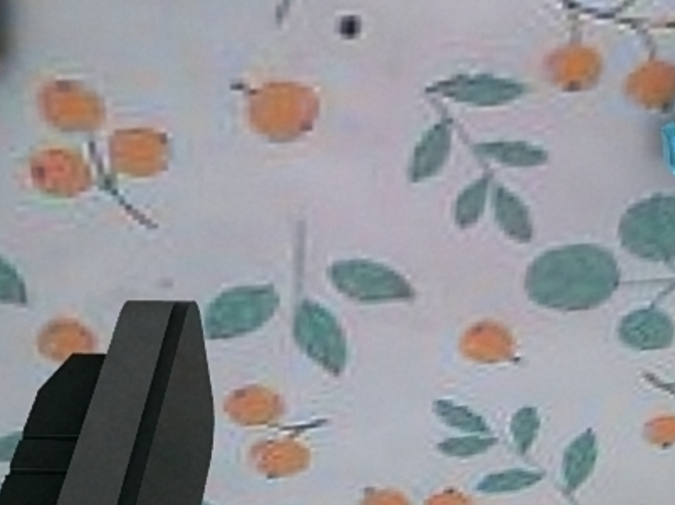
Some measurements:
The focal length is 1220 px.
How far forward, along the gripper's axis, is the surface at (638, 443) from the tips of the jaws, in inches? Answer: 10.3 inches
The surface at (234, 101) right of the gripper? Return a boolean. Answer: False
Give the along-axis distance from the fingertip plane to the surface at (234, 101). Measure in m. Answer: 0.269 metres
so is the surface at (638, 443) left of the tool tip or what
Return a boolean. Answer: False
